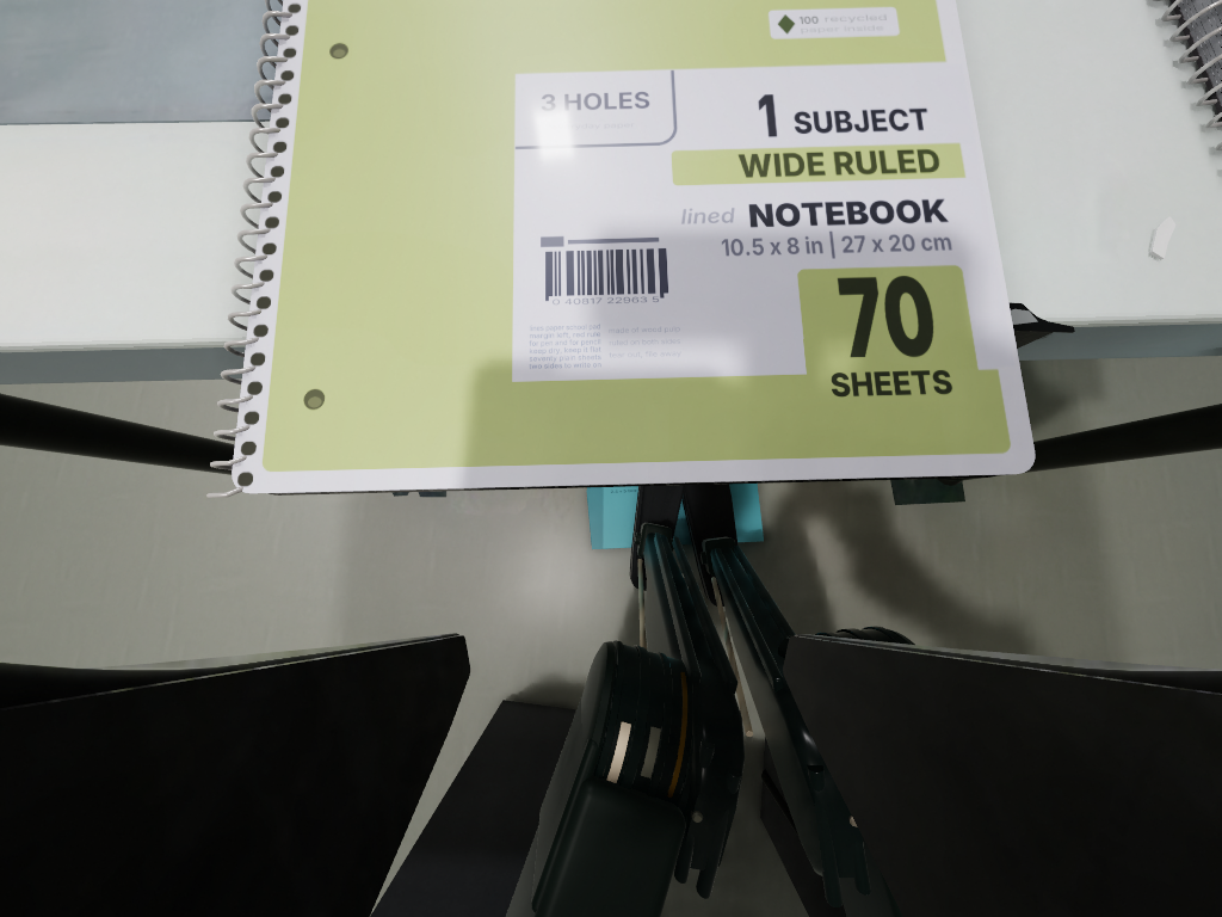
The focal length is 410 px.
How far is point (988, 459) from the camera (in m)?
0.10
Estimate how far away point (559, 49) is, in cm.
12.2
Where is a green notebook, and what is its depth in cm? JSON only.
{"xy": [832, 246], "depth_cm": 11.3}
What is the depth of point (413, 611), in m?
0.82
